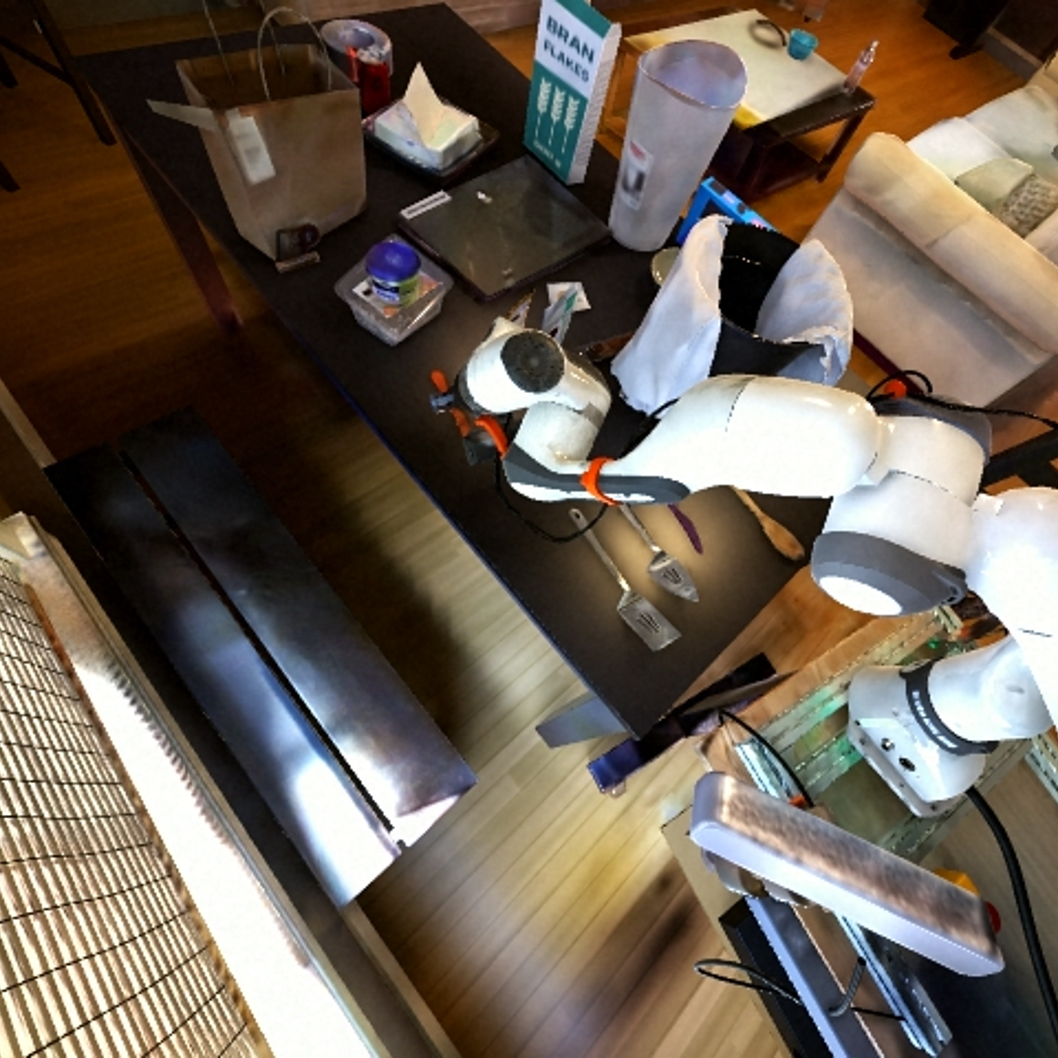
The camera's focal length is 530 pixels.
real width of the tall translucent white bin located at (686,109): 0.18 m.
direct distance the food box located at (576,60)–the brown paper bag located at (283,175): 0.65 m.
